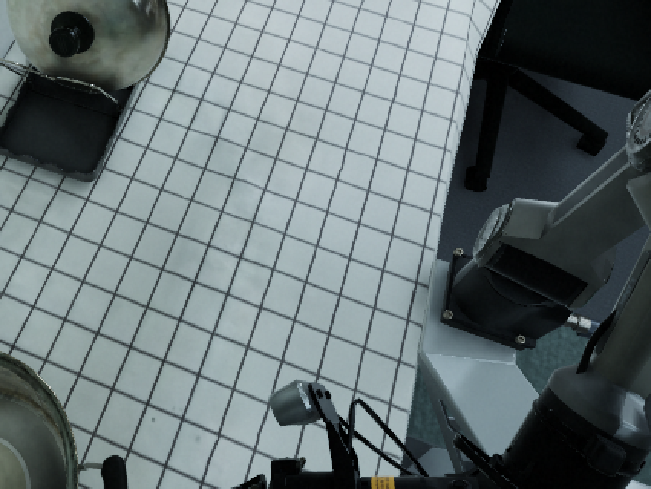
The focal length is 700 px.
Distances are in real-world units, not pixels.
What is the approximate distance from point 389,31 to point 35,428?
0.694m

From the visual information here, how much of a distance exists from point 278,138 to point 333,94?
0.106 metres

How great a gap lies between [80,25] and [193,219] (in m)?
0.266

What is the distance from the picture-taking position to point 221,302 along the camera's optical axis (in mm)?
798

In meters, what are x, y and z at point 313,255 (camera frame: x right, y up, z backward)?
(-0.020, -0.009, -0.846)

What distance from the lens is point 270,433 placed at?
2.496 ft

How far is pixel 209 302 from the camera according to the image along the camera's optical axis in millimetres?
794

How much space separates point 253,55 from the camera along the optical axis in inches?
36.97

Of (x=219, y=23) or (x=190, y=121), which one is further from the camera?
(x=219, y=23)

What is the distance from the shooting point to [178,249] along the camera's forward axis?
2.655 ft

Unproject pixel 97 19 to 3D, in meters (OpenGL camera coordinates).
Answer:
(-0.258, 0.256, -0.738)

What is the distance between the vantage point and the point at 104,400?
0.729 m

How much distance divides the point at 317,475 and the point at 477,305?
34.2 cm

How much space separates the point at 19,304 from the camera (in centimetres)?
74.0

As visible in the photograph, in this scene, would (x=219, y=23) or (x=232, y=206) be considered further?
(x=219, y=23)

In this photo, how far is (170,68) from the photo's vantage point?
90.1cm

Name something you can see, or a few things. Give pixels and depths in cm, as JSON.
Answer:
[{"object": "black rack", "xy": [52, 109], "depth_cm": 83.5}, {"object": "silver pot lid", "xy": [120, 40], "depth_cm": 76.1}]
